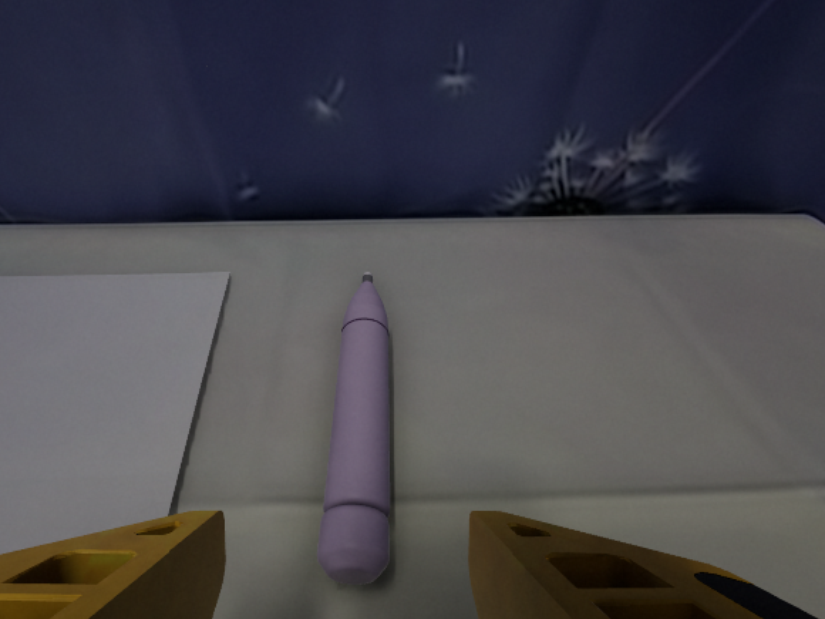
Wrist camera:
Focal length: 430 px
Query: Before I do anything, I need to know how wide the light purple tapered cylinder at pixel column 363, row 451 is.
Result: 2.0 centimetres
